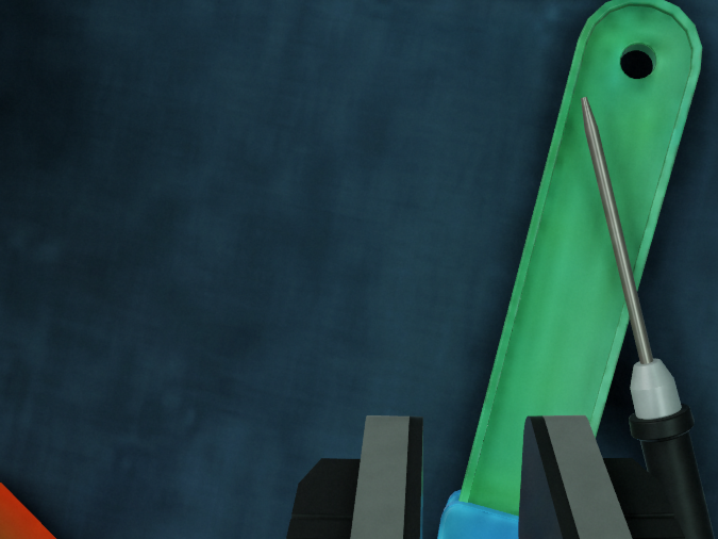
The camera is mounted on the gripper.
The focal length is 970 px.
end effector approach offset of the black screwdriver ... 3.6 inches
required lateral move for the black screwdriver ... Right
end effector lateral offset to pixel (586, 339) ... 1.3 inches to the right
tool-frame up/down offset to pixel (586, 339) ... 1.2 inches down
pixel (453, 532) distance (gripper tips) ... 4.5 inches
